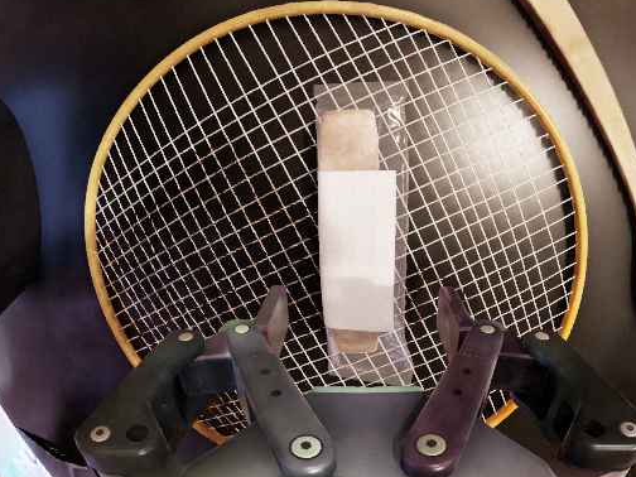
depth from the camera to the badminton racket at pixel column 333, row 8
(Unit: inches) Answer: about 5.6 inches
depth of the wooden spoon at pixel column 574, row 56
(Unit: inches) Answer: about 5.1 inches
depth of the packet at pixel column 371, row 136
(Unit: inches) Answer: about 5.5 inches
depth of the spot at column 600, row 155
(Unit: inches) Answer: about 6.0 inches
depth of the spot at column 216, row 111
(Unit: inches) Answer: about 6.5 inches
